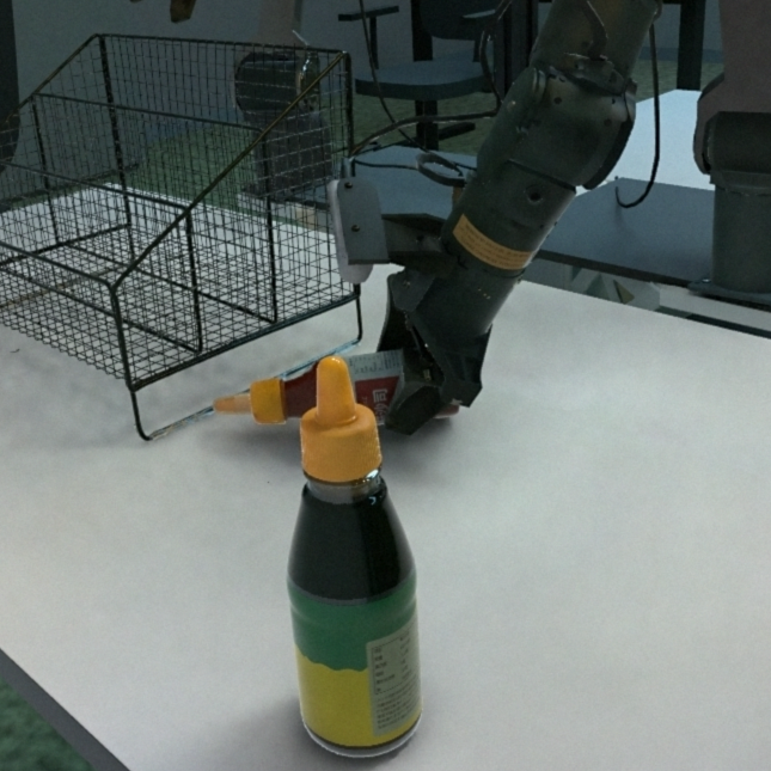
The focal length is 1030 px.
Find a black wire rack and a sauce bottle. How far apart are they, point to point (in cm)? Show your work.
Black wire rack: pixel (132, 386), depth ~ 70.8 cm
Sauce bottle: pixel (361, 536), depth ~ 40.5 cm
Difference in the image plane ~ 15.2 cm
Depth difference = 70.8 - 40.5 = 30.3 cm
Straight-line distance = sqrt(difference in the image plane**2 + depth difference**2) = sqrt(15.2**2 + 30.3**2) = 33.9 cm
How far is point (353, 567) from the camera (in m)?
0.406
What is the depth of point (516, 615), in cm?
52.6
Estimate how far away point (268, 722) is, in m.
0.471
